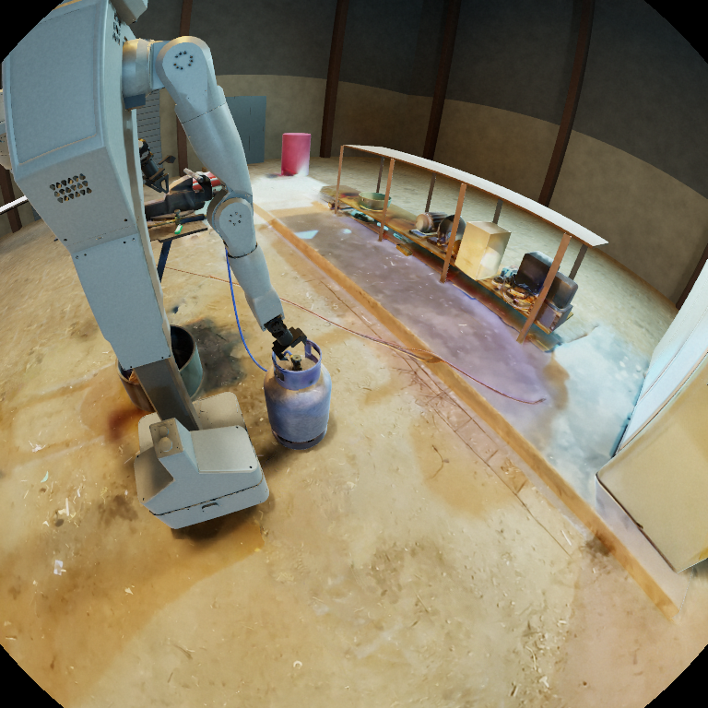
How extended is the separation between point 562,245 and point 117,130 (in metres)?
2.200

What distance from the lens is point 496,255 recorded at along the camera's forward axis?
2352 millimetres

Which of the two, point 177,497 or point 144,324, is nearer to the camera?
point 144,324

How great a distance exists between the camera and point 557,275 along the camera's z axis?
6.244 ft

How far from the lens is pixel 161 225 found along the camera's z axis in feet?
3.469

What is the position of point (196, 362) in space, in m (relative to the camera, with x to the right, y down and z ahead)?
(-0.886, 0.049, 1.628)

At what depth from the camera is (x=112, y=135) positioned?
0.315 metres

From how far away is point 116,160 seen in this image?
0.357m

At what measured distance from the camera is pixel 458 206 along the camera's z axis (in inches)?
88.45

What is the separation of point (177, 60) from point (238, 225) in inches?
17.78

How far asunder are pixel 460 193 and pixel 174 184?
2032 millimetres

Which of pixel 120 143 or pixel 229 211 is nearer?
pixel 120 143

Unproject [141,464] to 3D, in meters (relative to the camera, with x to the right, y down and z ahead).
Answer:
(-0.781, 0.405, 0.928)

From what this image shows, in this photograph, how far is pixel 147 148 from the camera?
766mm

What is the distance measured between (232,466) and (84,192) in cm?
90.9

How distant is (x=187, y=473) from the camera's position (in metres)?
0.838

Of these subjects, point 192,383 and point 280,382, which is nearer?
point 280,382
